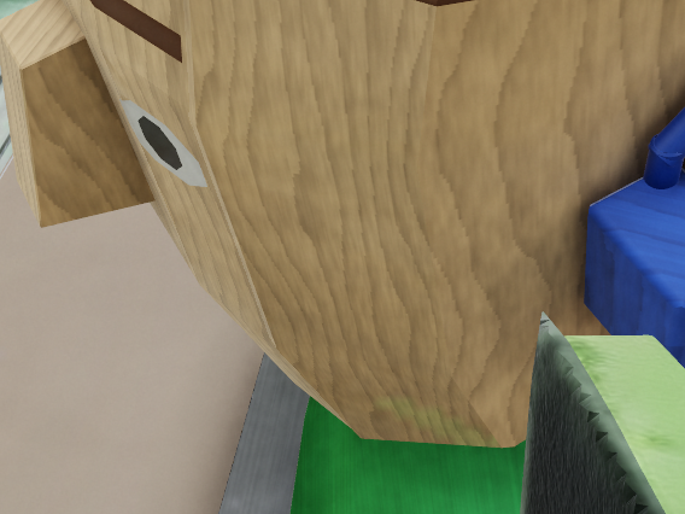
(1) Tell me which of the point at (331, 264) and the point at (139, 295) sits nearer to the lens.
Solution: The point at (331, 264).
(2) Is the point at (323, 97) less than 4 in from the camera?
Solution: No.
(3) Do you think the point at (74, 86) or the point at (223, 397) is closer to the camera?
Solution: The point at (74, 86).
